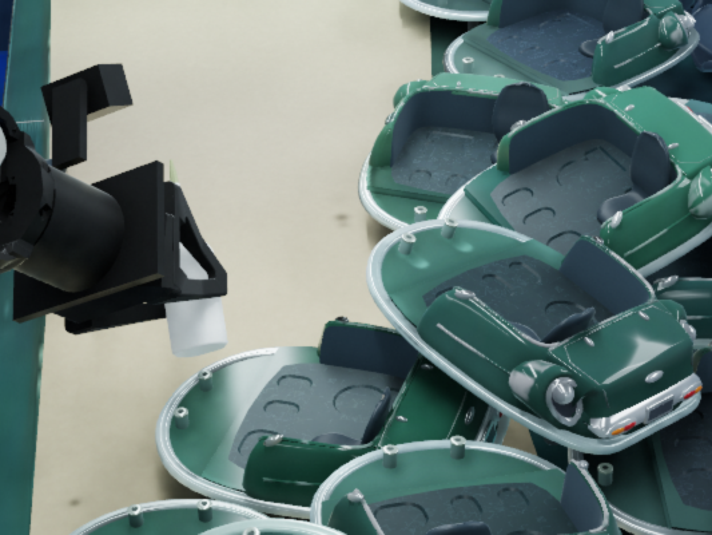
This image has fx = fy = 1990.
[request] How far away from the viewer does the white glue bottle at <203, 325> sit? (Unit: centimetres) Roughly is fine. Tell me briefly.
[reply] It's about 112 centimeters away.
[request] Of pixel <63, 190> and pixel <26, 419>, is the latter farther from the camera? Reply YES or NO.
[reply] YES
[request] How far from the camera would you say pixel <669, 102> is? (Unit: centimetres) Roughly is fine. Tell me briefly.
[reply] It's 123 centimeters away.
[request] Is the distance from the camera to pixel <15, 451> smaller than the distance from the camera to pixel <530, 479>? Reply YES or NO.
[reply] NO
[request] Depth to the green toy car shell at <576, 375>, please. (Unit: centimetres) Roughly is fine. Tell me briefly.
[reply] Depth: 102 centimeters.
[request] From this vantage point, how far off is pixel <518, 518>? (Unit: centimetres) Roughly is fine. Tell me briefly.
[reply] Its depth is about 98 centimeters.
